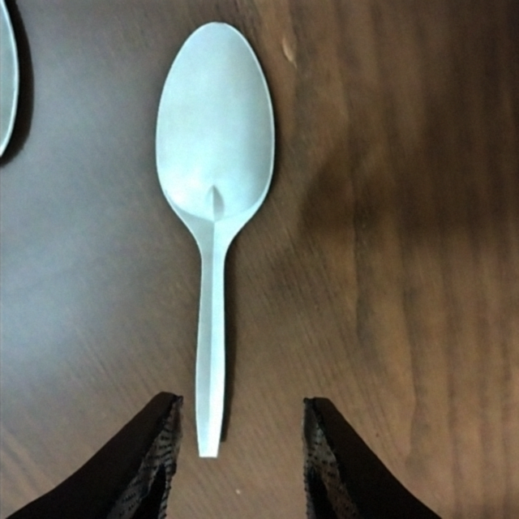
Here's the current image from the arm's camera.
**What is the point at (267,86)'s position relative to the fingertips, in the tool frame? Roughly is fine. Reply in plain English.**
Shift 1 centimetre right, 7 centimetres up and 6 centimetres forward.

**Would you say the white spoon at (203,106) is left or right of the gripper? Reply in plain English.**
The answer is left.

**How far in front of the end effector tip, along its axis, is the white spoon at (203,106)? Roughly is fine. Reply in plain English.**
It's 5 centimetres.

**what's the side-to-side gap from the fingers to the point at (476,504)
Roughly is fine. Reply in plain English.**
Roughly 12 centimetres right.

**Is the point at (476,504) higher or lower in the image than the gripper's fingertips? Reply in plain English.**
In the image, the point at (476,504) appears lower than the gripper's fingertips.

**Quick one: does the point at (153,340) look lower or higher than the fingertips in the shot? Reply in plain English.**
The point at (153,340) is higher in the shot.

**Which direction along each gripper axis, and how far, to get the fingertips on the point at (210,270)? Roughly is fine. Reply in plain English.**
The fingertips need to go 1 centimetre left, 1 centimetre up and 5 centimetres forward.

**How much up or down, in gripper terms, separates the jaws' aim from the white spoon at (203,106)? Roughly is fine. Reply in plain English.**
That's 7 centimetres up, gripper frame.

